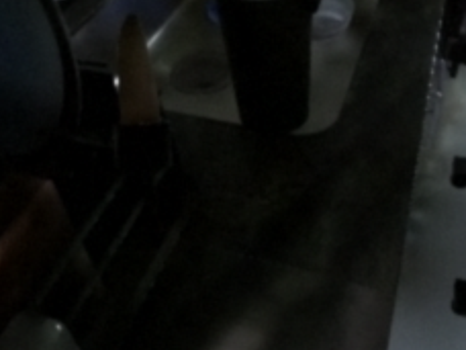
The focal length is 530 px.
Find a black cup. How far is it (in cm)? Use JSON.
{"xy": [272, 72], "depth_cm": 45.3}
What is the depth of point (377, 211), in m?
0.46
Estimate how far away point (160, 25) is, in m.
0.94
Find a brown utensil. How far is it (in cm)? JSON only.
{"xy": [135, 82], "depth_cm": 35.2}
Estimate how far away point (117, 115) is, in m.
0.42
